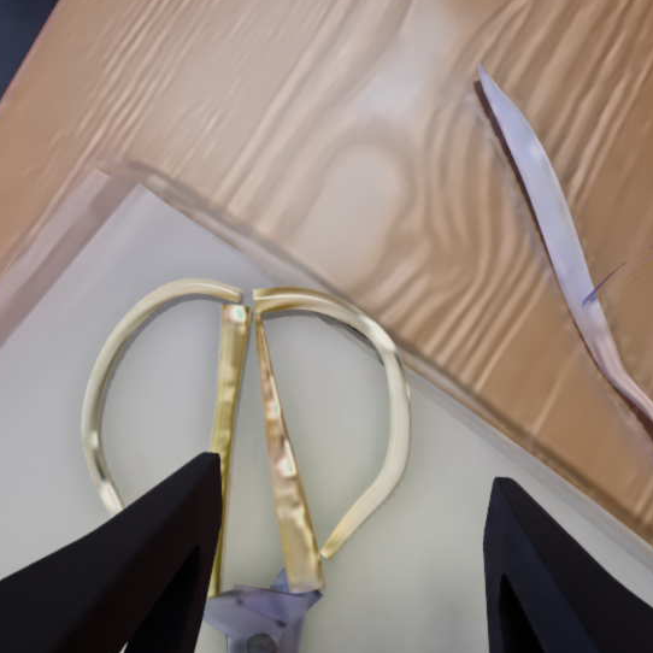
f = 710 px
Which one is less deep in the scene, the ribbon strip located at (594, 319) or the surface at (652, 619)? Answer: surface at (652, 619)
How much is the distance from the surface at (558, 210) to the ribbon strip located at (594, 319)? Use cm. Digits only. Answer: 3.4
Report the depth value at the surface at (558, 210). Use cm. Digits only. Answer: 20.7
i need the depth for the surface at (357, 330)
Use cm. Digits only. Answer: 21.0
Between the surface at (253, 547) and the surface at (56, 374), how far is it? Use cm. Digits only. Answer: 7.6
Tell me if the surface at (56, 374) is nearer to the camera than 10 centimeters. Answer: no
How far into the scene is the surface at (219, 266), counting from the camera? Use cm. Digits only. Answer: 20.7
